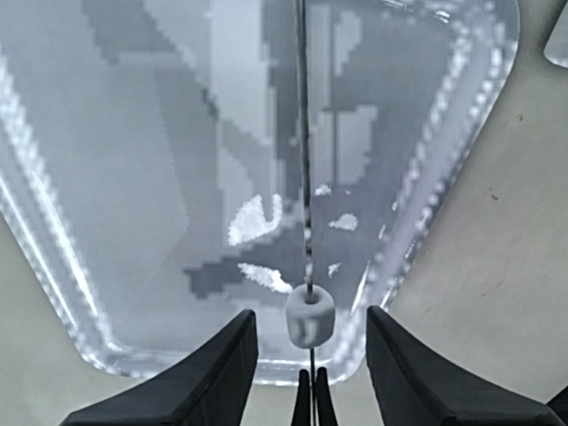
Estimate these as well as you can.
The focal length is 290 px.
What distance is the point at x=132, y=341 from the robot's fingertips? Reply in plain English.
15.6 cm away.
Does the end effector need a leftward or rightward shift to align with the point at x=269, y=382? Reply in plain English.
The point at x=269, y=382? left.
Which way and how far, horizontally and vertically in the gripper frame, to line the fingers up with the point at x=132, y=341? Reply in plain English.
Shift 12.6 cm left and 5.9 cm down.
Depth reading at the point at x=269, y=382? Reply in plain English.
Depth: 22.3 cm.
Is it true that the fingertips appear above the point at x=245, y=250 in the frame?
No.
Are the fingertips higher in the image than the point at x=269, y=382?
Yes.
